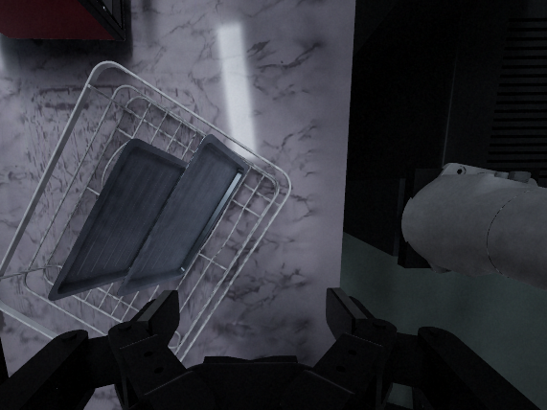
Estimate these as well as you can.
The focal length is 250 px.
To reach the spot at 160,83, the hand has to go left.
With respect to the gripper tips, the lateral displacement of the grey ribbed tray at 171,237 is 11.3 centimeters left.
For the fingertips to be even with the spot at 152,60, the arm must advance 29.6 centimeters.
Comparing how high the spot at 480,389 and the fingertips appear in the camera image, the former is lower.
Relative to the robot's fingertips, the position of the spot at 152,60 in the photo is higher.
